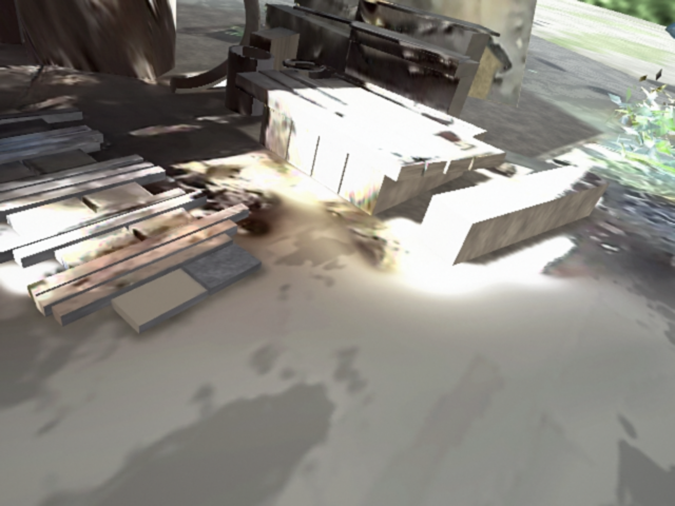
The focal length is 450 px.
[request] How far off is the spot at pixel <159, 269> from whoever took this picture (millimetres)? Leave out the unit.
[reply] 485
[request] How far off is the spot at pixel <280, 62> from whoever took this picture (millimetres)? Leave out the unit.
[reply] 987
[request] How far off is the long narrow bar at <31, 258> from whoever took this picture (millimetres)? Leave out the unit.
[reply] 463
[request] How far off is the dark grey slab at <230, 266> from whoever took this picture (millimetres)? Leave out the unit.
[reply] 518
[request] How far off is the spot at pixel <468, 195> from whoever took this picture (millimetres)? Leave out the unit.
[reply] 663
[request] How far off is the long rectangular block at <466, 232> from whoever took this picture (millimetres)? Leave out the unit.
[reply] 607
